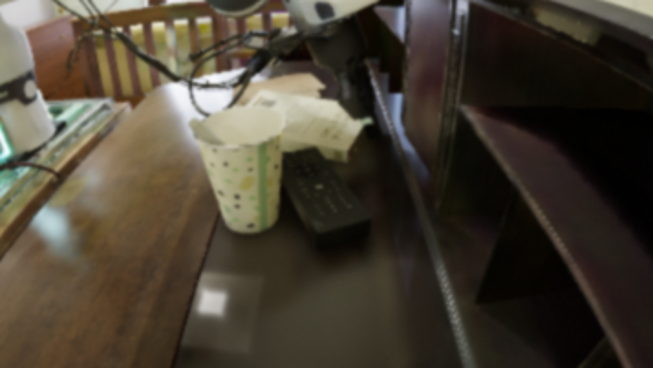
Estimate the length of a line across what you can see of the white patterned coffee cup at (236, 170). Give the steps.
Real size ≈ 12.7 cm
Endpoints: (231, 228), (242, 106)
Size in the image = sqrt((242 - 231)^2 + (228 - 106)^2) = 122 px
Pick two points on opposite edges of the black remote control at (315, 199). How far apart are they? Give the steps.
Real size ≈ 6.0 cm
Endpoints: (297, 210), (345, 184)
Size in the image = sqrt((345 - 297)^2 + (210 - 184)^2) = 55 px
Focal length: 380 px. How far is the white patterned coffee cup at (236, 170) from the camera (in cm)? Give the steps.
Depth = focal length * real size / size in the image = 380 * 12.7 / 122 = 39.6 cm
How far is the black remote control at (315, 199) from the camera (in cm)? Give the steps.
Depth = focal length * real size / size in the image = 380 * 6.0 / 55 = 41.5 cm
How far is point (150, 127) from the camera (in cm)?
67.9
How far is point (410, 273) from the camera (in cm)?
32.6
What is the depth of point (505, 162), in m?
0.237
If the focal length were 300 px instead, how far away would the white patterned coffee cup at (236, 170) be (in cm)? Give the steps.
Depth = focal length * real size / size in the image = 300 * 12.7 / 122 = 31.2 cm
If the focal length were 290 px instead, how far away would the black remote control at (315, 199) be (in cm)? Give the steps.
Depth = focal length * real size / size in the image = 290 * 6.0 / 55 = 31.6 cm
